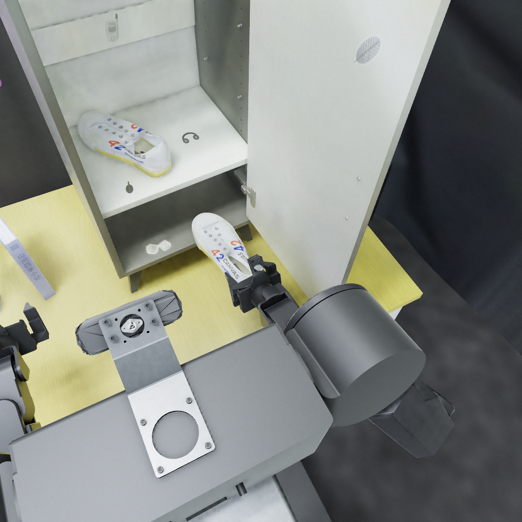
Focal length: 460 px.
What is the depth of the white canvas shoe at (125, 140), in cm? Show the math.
Physical size ≈ 9.1 cm
Edges: (117, 159), (134, 123)
Size in the image = √((134 - 117)² + (159 - 123)²) = 40 px
Depth = focal length × physical size / size in the image = 460 × 9.1 / 40 = 104.7 cm
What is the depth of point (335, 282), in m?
0.93
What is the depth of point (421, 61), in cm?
51.6
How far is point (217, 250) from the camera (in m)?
1.08
